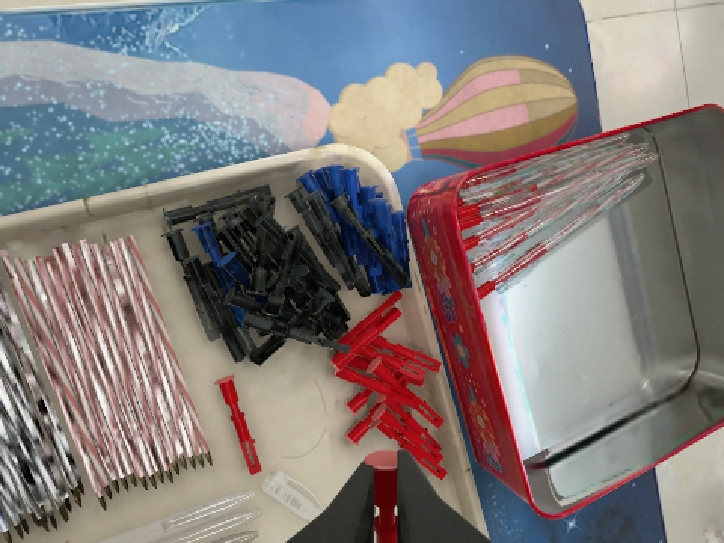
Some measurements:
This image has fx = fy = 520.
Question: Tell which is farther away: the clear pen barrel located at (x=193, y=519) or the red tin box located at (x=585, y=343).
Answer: the red tin box

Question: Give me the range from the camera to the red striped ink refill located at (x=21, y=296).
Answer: 24.2 centimeters

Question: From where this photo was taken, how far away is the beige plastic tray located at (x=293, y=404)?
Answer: 28.2 centimeters

